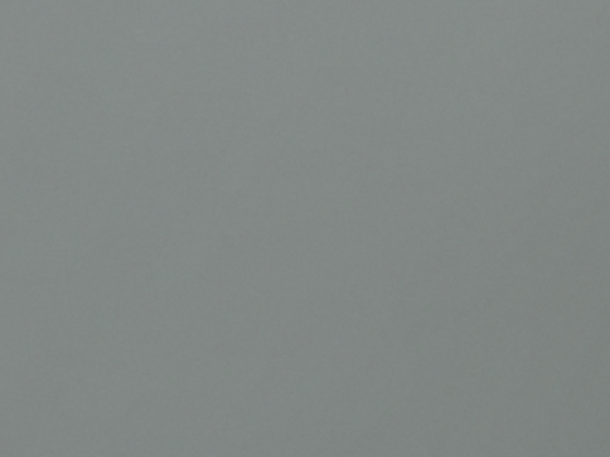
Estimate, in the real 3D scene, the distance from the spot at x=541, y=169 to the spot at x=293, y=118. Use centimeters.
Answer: 10.9
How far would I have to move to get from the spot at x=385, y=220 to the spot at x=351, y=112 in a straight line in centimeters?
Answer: 6.3
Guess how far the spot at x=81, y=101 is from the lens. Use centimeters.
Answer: 76.7
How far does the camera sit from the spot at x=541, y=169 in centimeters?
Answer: 82.8
